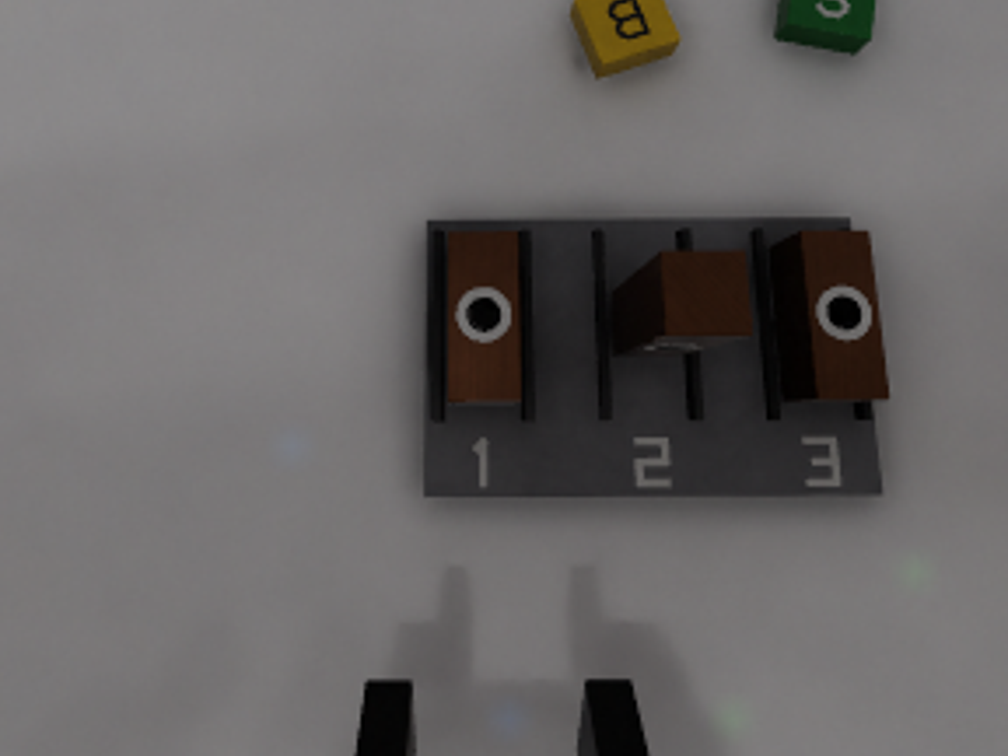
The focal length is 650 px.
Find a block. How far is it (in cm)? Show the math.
Pixel: (491, 313)
Edges: (484, 231), (484, 401)
Apparent span = 401 - 231 = 170 px
Physical span: about 4.4 cm
Depth = focal length * physical span / apparent span = 650 * 4.4 / 170 = 16.8 cm
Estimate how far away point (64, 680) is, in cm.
17.4
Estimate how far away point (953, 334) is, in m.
0.191
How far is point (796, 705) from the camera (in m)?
0.173
